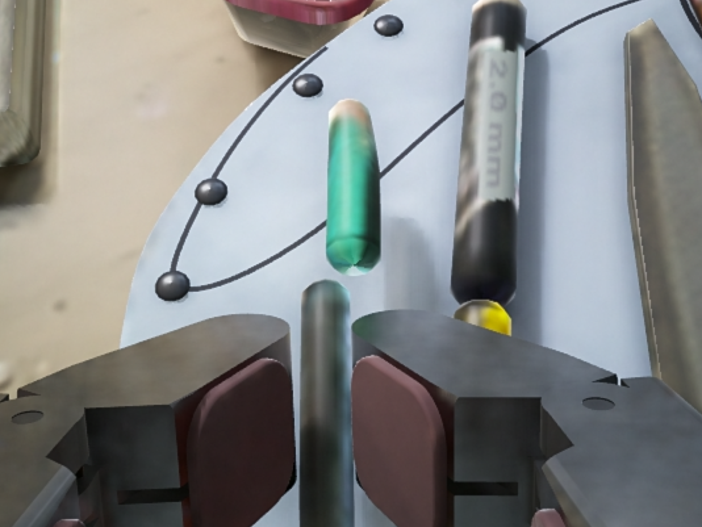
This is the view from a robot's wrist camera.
<question>I need the actual distance from the spot at pixel 661,182 to the spot at pixel 502,4, not the on-screen one. In cm, please. A rough figure will do. Don't use digits.</question>
<answer>Seven centimetres.</answer>
<question>Depth reading at the spot at pixel 502,4 in cm? A rough figure will do. Don't use digits.</question>
<answer>Twenty-eight centimetres.</answer>
<question>Quick one: depth of the pen at pixel 327,380 in cm? A rough figure will do. Don't use digits.</question>
<answer>Twenty-one centimetres.</answer>
